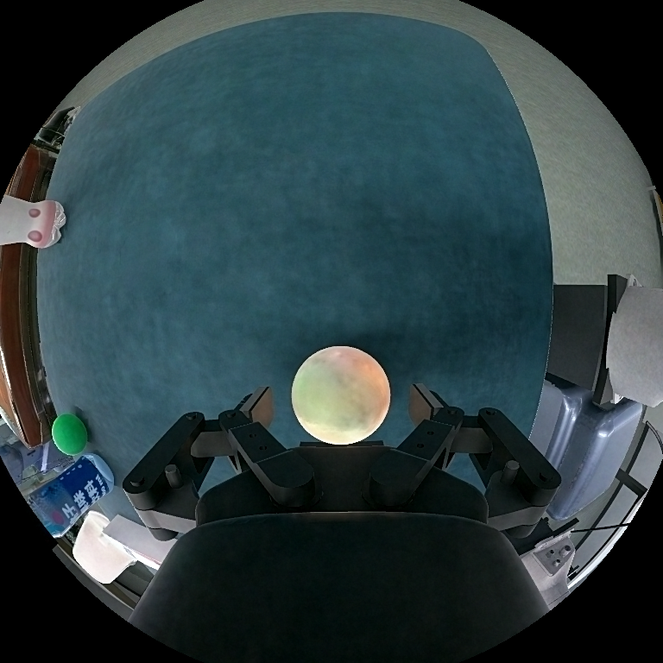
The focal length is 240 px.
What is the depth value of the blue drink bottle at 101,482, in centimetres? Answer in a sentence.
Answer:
The depth is 18.9 centimetres.
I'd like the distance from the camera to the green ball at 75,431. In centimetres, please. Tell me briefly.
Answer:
18.1 centimetres or so.
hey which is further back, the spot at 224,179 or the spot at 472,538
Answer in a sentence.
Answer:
It would be the spot at 224,179.
